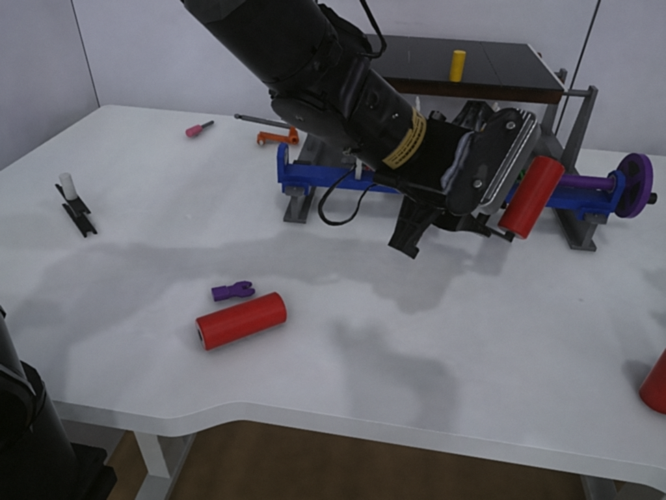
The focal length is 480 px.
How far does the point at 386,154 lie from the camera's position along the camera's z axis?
353 mm

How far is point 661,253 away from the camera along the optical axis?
561 millimetres

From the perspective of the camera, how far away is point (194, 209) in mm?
603

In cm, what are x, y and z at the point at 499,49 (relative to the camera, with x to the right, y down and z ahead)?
(22.8, -27.3, 65.7)

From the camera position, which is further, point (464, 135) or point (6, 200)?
point (6, 200)

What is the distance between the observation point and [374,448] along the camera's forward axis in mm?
1162

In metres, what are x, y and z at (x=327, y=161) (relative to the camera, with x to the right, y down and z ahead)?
(-0.008, -0.131, 0.709)

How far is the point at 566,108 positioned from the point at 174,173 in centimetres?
61.2

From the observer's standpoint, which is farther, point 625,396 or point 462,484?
point 462,484

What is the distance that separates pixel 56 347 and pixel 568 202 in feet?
1.760

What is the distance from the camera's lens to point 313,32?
0.917 ft

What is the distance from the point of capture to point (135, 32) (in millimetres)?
803

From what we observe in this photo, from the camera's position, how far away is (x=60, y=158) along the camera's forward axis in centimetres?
70.4

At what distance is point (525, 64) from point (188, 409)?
552 millimetres

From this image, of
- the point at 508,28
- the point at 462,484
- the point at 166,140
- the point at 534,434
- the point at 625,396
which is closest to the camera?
the point at 534,434

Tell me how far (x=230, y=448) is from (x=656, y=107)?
1.098 metres

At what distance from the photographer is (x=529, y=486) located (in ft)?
3.607

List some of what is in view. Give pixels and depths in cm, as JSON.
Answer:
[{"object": "roller", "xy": [257, 316], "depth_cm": 42.0}, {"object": "small purple forked connector", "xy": [224, 291], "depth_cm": 46.9}, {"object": "black h-shaped bracket", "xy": [71, 198], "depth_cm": 55.4}]
